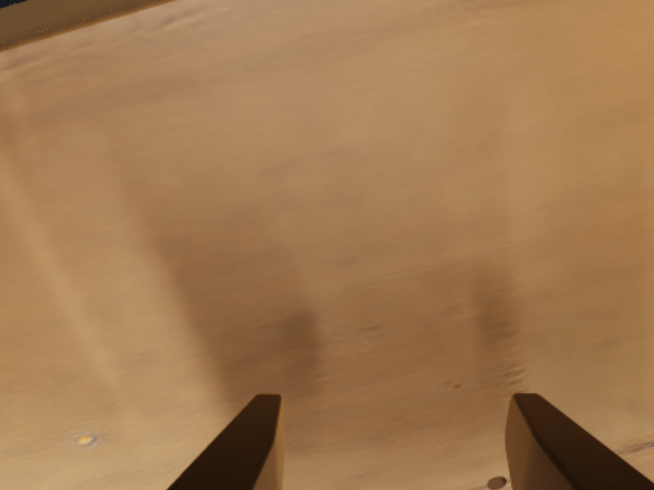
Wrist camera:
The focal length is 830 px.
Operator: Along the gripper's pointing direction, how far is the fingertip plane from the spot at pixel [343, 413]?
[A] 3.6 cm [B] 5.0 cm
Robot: B
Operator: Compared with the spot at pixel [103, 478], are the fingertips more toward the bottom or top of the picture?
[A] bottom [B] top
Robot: B
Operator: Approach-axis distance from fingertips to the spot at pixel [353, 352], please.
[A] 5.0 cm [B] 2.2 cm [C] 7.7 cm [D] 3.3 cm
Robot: A
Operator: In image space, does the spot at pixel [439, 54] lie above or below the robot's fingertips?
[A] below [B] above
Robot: B
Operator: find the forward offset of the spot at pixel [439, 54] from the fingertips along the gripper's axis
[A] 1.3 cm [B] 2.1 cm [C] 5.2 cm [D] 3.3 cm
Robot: C
